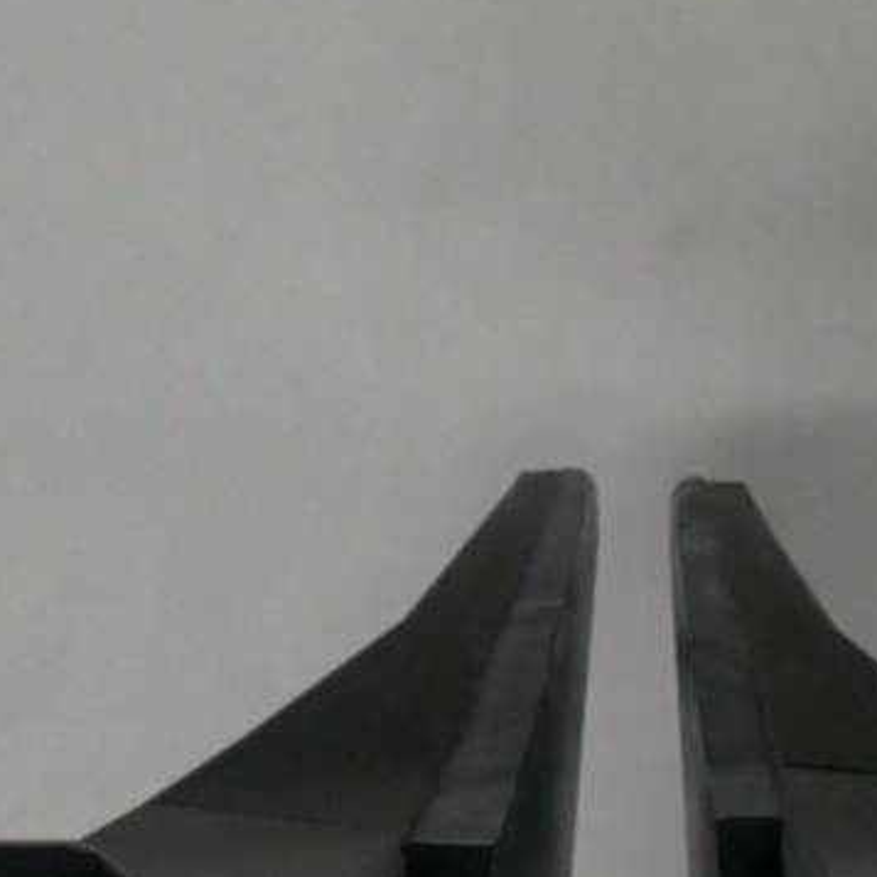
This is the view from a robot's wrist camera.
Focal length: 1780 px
**Question:** Along the approach direction, how far must the gripper still advance to reach point (605, 323) (inches)?
**Answer:** approximately 1.3 inches

**Question:** hand lined up w/ point (605, 323) to within 1.8 inches? (yes/no)
**Answer:** yes

